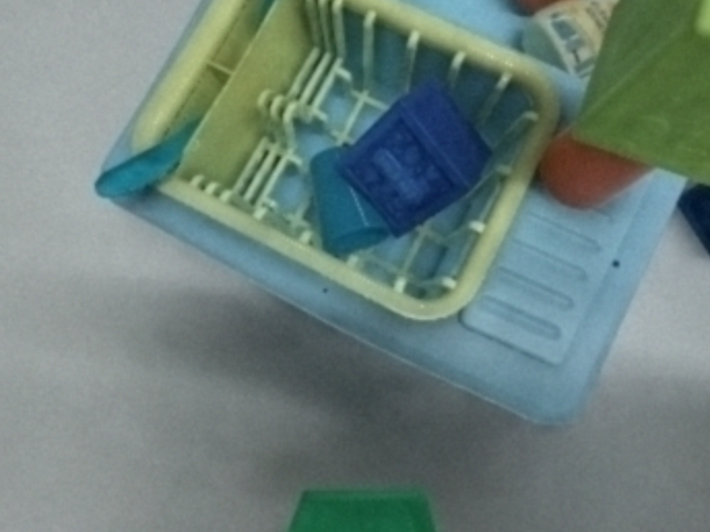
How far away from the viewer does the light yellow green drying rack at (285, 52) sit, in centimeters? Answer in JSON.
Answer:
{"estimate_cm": 22}
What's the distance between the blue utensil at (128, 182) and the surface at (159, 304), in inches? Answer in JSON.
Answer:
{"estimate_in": 6}
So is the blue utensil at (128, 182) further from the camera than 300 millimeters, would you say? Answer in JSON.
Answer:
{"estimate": false}
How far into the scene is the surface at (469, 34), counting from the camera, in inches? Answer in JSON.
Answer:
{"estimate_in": 7}
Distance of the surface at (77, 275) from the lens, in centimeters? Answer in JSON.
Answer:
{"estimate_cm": 30}
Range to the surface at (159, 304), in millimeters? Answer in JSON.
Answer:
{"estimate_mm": 291}
